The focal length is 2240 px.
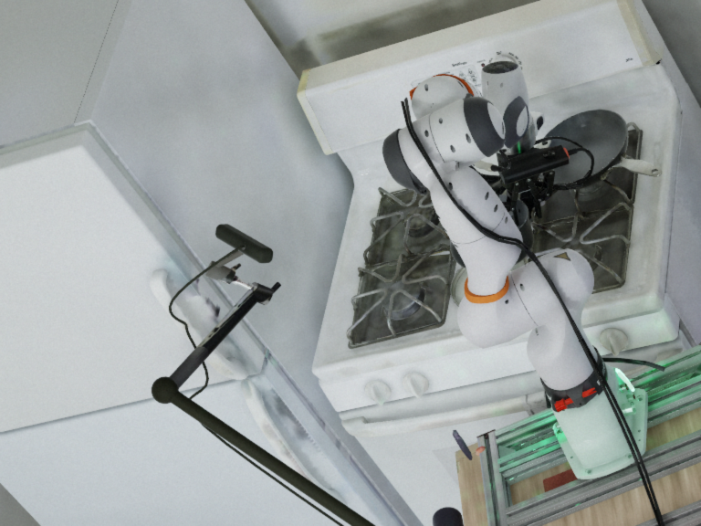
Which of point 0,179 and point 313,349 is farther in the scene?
point 313,349

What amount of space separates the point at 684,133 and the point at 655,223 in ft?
0.995

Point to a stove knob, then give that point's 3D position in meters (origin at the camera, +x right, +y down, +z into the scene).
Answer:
(616, 342), at (0.512, 0.154, 4.316)

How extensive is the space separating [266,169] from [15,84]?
59.6 centimetres

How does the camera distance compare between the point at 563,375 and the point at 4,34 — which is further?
the point at 4,34

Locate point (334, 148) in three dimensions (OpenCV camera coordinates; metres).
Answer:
(-0.034, -0.247, 4.839)

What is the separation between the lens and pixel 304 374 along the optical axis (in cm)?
461.8

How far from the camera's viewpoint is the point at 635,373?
424.0cm

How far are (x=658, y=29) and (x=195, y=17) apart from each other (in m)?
1.000

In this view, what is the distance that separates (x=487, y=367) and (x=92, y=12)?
1.046m

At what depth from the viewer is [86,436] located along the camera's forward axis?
15.468 feet

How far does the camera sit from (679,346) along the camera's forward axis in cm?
430.8

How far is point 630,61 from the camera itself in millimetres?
4525

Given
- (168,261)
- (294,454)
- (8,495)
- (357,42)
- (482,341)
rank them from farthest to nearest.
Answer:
1. (8,495)
2. (357,42)
3. (294,454)
4. (168,261)
5. (482,341)

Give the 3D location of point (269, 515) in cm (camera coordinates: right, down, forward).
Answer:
(-17.3, 54.2, 481.3)

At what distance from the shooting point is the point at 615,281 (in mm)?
4364

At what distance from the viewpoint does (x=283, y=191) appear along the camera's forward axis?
471.1 centimetres

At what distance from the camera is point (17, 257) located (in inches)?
170.25

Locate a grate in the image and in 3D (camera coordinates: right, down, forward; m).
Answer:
(360, 272), at (0.022, 0.020, 4.712)
